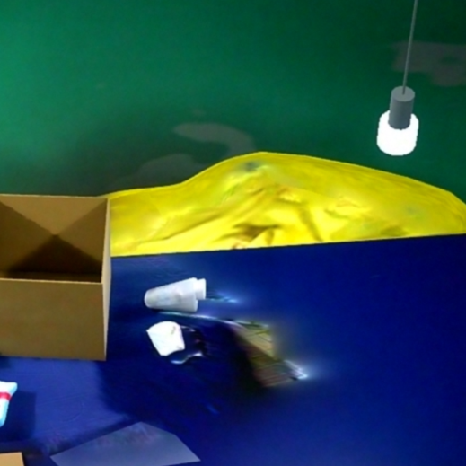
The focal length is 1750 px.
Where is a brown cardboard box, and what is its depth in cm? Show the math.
Pixel: (26, 305)
Opposite edges: (41, 358), (47, 195)
Span in the image = sqrt((47 - 41)^2 + (358 - 195)^2) = 163 px
Real span ≈ 42.6 cm
Depth = focal length * real span / span in the image = 1750 * 42.6 / 163 = 457.4 cm
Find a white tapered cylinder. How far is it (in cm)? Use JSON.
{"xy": [186, 298], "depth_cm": 463.3}
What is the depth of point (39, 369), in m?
4.588
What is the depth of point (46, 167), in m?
6.149
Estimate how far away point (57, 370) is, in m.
4.583
